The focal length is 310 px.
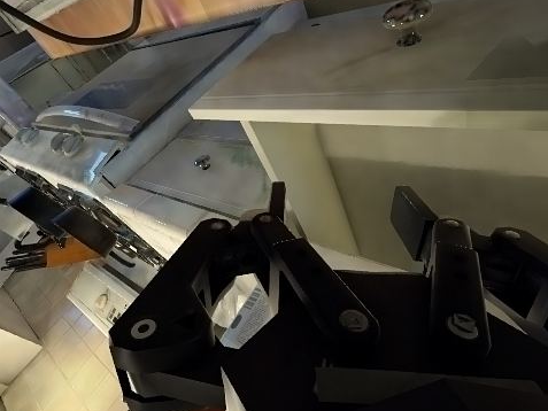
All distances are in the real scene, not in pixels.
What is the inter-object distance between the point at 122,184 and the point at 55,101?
4.576 ft

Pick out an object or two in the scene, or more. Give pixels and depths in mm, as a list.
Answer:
- black saucepan (44,214): 979 mm

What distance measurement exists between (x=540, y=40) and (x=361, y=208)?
331 millimetres

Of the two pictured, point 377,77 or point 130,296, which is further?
point 130,296

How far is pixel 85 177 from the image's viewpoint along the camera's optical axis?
62.2 centimetres

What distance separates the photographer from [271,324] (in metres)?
0.081

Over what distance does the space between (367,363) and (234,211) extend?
394 millimetres

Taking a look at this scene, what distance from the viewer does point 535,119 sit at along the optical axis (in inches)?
5.51

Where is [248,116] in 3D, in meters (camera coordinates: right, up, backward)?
(-0.021, 0.074, -0.252)

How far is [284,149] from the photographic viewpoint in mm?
353

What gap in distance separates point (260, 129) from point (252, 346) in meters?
0.265

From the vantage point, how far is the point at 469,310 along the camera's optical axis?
0.248 feet

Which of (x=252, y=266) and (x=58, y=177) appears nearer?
(x=252, y=266)

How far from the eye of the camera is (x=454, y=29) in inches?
7.93

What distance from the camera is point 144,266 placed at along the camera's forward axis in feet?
4.057

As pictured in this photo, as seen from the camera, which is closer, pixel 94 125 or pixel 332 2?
pixel 94 125

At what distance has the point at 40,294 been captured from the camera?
1.556 m

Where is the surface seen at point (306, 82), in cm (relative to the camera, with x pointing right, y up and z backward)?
(2.4, 9.4, -22.9)
